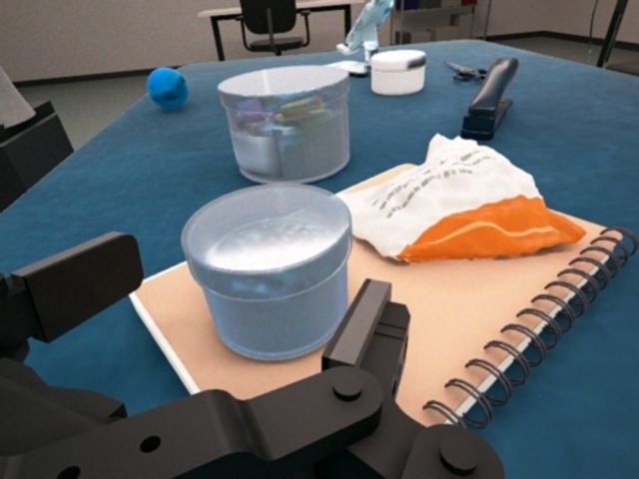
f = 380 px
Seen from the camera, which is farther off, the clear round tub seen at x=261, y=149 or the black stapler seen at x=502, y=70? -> The black stapler.
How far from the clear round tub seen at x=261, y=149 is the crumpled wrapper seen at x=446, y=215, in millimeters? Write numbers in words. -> One hundred fifty-four millimetres.
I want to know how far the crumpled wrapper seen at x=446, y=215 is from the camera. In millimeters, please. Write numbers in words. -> One hundred seventy-seven millimetres.
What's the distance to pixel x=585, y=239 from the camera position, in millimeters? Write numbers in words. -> One hundred eighty-eight millimetres.
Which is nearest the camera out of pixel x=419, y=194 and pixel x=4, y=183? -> Pixel x=419, y=194.
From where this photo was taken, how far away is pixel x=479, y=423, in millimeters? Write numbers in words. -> One hundred twenty-three millimetres.
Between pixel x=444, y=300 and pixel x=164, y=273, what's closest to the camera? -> Pixel x=444, y=300.
